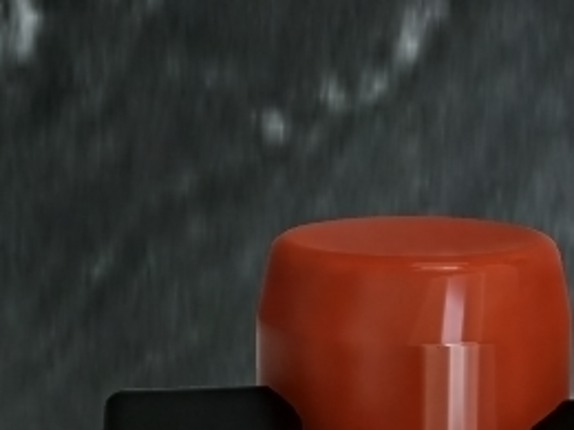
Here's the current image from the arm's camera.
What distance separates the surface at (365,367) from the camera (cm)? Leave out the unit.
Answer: 7.2
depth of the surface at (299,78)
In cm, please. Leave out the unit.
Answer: 31.4
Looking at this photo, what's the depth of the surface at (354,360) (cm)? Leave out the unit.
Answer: 7.2
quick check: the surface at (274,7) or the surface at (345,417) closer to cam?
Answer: surface at (345,417)
